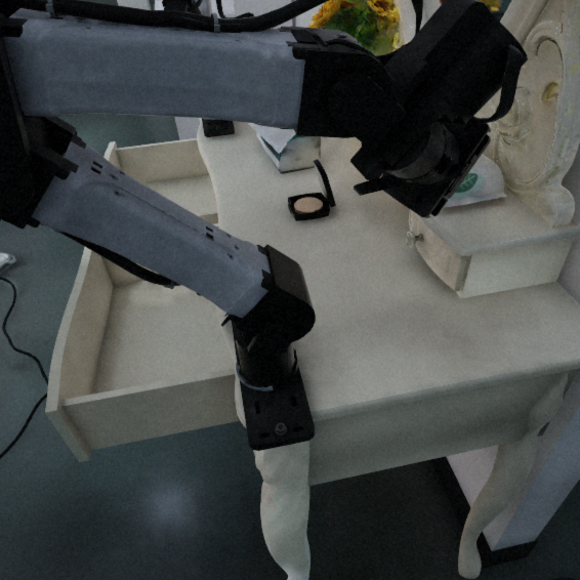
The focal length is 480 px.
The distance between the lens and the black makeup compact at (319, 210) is 0.81 meters.
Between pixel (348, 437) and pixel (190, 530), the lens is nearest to pixel (348, 437).
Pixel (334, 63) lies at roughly 0.32 meters from the camera.
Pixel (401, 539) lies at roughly 1.12 meters from the camera.
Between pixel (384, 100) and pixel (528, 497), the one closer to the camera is pixel (384, 100).
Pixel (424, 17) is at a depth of 0.87 meters.
